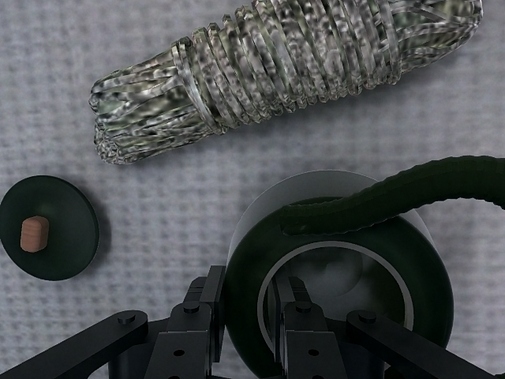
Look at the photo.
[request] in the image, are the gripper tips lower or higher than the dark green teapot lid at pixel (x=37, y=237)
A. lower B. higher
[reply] A
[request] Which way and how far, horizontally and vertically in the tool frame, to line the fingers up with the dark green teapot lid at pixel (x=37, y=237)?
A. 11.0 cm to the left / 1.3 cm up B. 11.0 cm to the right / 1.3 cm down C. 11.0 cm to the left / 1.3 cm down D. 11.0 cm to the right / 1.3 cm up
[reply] A
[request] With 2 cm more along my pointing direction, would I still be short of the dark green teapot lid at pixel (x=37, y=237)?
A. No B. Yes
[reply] B
